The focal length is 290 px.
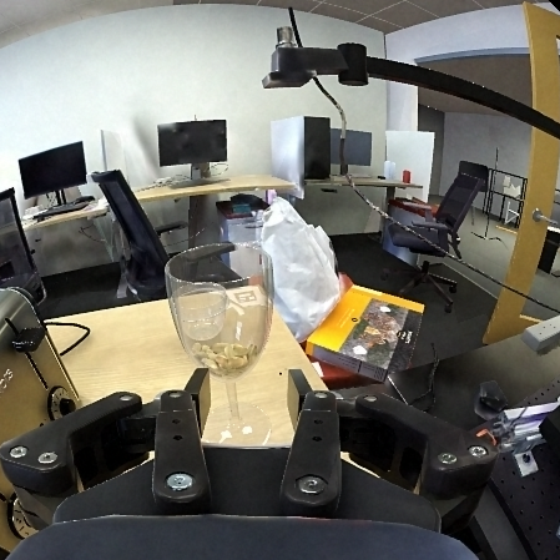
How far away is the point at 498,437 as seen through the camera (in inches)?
10.98

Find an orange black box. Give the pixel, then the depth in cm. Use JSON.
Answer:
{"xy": [379, 318], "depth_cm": 77.7}

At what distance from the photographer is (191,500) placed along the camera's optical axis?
4.0cm

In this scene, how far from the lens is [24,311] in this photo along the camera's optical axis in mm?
218

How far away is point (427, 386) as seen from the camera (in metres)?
0.392

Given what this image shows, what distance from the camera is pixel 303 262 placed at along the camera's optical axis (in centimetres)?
73.9

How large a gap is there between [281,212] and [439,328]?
5.055ft

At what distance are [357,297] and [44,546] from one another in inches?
35.77

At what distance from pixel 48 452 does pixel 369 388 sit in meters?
0.725

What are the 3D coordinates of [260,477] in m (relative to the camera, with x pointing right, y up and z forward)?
(-0.004, -0.046, 0.058)

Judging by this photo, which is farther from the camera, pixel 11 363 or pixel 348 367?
pixel 348 367

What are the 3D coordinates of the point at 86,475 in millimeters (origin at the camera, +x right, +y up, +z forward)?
(-61, -63, 64)

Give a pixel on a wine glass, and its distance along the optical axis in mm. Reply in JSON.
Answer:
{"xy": [227, 319], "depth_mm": 189}

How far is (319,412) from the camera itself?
0.262 ft

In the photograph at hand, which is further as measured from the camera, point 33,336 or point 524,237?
point 524,237

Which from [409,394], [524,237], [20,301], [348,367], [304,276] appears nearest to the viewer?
[20,301]

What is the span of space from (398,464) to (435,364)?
41.8cm

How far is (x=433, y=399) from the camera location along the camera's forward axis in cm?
35.9

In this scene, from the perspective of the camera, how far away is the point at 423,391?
0.383 meters
